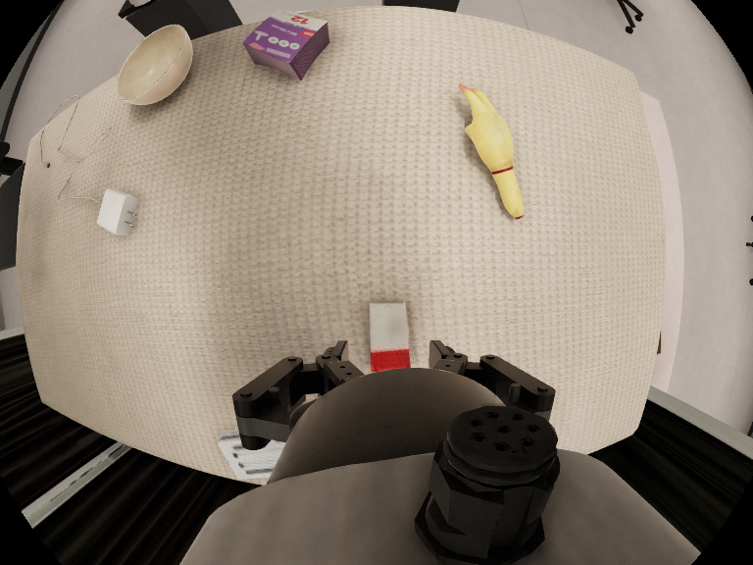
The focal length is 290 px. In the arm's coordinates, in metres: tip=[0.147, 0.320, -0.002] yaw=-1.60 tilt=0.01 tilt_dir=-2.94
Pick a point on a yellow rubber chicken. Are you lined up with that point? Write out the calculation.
Yellow rubber chicken: pixel (497, 149)
Going straight down, the gripper lands at: (386, 332)
Offset right in the image: about 0.103 m
Offset up in the image: about 0.171 m
Image right, in the arm's axes = (cos(yaw), sin(yaw)) = (cos(-1.60), sin(-1.60)) = (-0.029, -1.000)
Image up, in the arm's axes = (-sin(yaw), cos(yaw)) = (1.000, -0.029)
Move = offset right * image right + offset up * image up = 0.103 * (-0.029, -1.000) + 0.171 * (1.000, -0.029) = (0.168, -0.108) m
Goal = tip + move = (0.147, 0.320) + (0.168, -0.108) = (0.315, 0.212) m
Distance to move = sqrt(0.168^2 + (-0.108)^2) = 0.200 m
Lined up (within 0.02 m)? 0.200 >= 0.02, so no
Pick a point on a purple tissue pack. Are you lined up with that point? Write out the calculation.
Purple tissue pack: pixel (286, 28)
Going straight down, the gripper lands at: (386, 332)
Offset right in the image: about -0.103 m
Offset up in the image: about 0.313 m
Image right, in the arm's axes = (cos(yaw), sin(yaw)) = (cos(-1.60), sin(-1.60)) = (-0.029, -1.000)
Image up, in the arm's axes = (-sin(yaw), cos(yaw)) = (1.000, -0.029)
Move = offset right * image right + offset up * image up = -0.103 * (-0.029, -1.000) + 0.313 * (1.000, -0.029) = (0.316, 0.094) m
Goal = tip + move = (0.147, 0.320) + (0.316, 0.094) = (0.463, 0.414) m
Distance to move = sqrt(0.316^2 + 0.094^2) = 0.330 m
Lined up (within 0.02 m)? 0.330 >= 0.02, so no
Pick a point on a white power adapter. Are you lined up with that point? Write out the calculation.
White power adapter: pixel (125, 205)
Going straight down, the gripper lands at: (386, 332)
Offset right in the image: about -0.306 m
Offset up in the image: about 0.137 m
Image right, in the arm's axes = (cos(yaw), sin(yaw)) = (cos(-1.60), sin(-1.60)) = (-0.029, -1.000)
Image up, in the arm's axes = (-sin(yaw), cos(yaw)) = (1.000, -0.029)
Move = offset right * image right + offset up * image up = -0.306 * (-0.029, -1.000) + 0.137 * (1.000, -0.029) = (0.146, 0.302) m
Goal = tip + move = (0.147, 0.320) + (0.146, 0.302) = (0.293, 0.622) m
Distance to move = sqrt(0.146^2 + 0.302^2) = 0.335 m
Lined up (within 0.02 m)? 0.335 >= 0.02, so no
